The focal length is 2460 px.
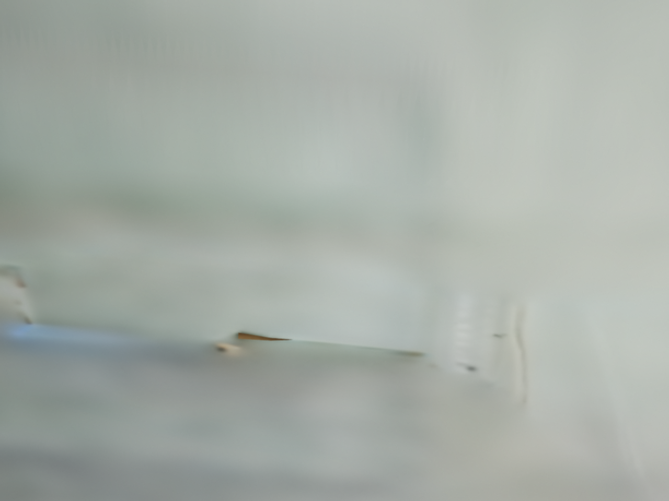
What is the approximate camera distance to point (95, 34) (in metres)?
3.406

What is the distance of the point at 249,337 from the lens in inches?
154.99

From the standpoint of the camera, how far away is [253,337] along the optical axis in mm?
3938

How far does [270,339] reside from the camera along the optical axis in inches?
155.22

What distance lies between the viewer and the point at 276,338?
3943 mm

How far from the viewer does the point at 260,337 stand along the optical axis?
12.932 feet
